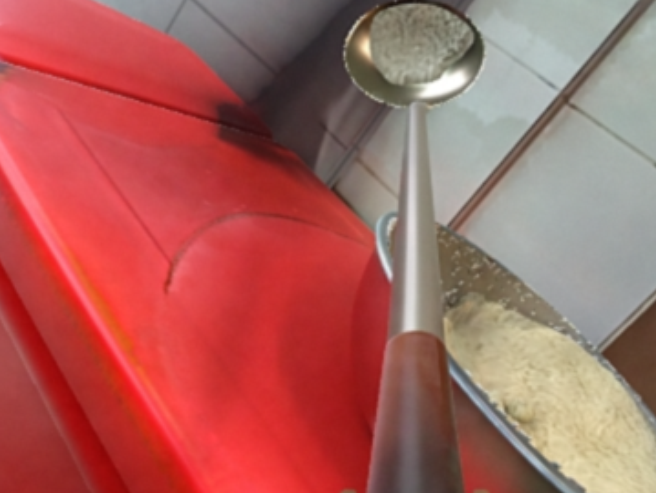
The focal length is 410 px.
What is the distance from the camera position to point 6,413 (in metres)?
0.391

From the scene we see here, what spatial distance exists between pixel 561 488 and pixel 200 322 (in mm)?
256

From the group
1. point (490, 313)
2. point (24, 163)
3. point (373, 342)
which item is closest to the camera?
point (373, 342)

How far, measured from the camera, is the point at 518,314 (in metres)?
0.504

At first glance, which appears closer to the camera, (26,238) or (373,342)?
(373,342)

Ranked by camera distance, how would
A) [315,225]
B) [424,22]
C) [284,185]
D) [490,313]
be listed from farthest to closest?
[284,185] > [315,225] > [490,313] > [424,22]

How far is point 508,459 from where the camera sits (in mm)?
214

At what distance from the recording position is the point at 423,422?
0.394 ft

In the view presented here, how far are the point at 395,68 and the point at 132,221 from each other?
11.49 inches

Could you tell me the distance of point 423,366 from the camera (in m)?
0.135

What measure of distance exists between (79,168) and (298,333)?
0.234 metres

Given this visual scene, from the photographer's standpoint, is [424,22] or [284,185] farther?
[284,185]

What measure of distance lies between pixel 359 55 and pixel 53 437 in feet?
1.334

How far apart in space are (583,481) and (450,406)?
0.972ft

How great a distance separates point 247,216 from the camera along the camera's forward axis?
1.647 ft

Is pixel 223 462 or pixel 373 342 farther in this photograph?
pixel 373 342

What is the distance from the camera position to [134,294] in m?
0.328

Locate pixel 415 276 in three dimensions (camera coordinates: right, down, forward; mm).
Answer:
(39, 12, 169)

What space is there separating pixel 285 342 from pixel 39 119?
0.984ft

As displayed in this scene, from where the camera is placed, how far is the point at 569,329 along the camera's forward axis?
1.552 ft

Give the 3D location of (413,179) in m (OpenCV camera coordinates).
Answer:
(0.053, -0.040, 0.232)

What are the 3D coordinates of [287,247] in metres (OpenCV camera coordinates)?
(-0.035, -0.003, 0.498)

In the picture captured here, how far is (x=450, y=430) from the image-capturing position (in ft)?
0.399
